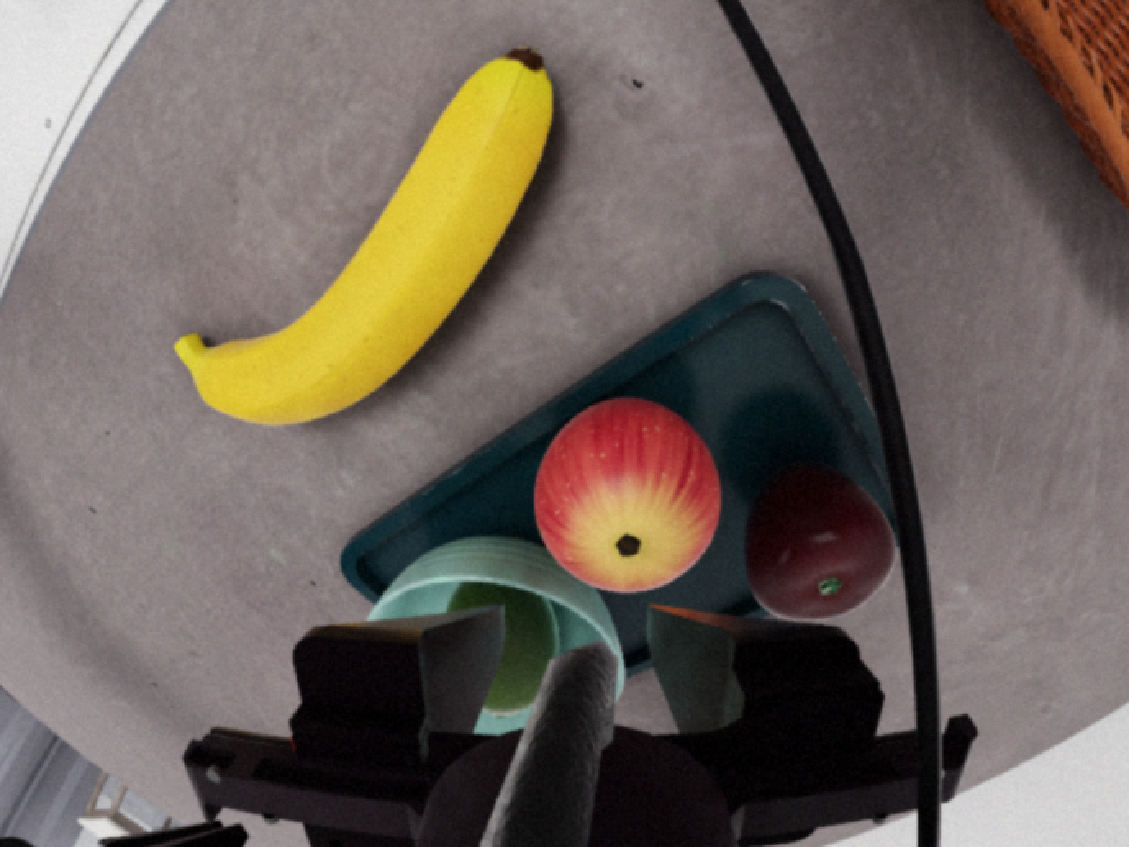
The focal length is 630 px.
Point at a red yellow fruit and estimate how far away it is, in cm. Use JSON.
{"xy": [610, 490], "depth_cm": 19.9}
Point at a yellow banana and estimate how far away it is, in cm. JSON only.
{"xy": [248, 384], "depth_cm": 22.6}
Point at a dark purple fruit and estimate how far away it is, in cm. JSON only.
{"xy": [810, 531], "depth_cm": 21.6}
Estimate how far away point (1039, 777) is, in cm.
41.9
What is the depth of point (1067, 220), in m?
0.20
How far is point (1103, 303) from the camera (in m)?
0.22
